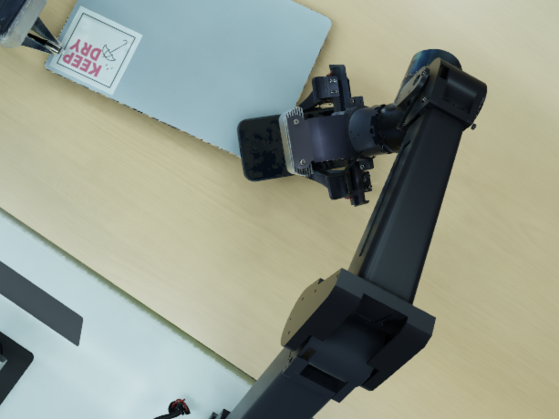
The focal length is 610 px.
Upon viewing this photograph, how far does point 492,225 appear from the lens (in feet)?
2.850

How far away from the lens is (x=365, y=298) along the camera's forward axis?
471 millimetres

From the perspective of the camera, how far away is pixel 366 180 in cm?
74.7

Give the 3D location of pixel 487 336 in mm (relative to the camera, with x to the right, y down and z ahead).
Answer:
(288, 174, 866)

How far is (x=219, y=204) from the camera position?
826 millimetres

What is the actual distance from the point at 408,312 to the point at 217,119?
0.429 m

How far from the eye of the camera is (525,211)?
0.874 meters

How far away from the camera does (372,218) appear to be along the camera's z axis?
537 mm

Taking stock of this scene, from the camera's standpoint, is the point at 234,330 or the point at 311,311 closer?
the point at 311,311

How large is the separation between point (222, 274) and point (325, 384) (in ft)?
1.031

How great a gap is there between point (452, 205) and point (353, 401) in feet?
0.982

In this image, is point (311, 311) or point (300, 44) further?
point (300, 44)

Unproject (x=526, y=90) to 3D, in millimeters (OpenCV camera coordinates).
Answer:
(359, -173, 877)

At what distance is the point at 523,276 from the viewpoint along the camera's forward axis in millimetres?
873

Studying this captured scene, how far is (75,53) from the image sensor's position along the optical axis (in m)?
0.786

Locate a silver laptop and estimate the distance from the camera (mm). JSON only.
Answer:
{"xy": [139, 42], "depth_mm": 794}

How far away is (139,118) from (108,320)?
268 millimetres

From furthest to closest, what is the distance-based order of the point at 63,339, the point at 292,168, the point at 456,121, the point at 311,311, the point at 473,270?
the point at 473,270 > the point at 63,339 > the point at 292,168 > the point at 456,121 > the point at 311,311
